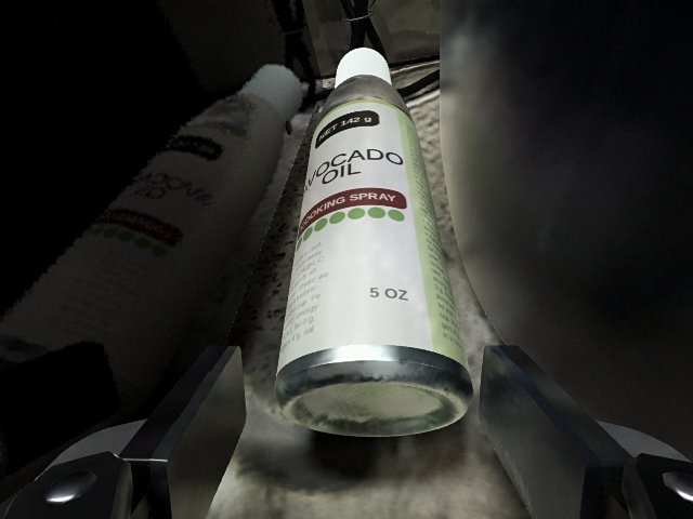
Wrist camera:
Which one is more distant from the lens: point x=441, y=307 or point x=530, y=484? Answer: The farther one is point x=441, y=307.
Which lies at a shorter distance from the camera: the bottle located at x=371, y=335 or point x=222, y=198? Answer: The bottle located at x=371, y=335 is closest.
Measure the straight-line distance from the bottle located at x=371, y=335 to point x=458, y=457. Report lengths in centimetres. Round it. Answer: Around 6cm.
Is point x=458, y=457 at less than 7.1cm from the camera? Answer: no
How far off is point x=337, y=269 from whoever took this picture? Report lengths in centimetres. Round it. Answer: Roughly 9cm.
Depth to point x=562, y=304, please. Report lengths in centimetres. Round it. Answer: Roughly 8cm from the viewpoint.
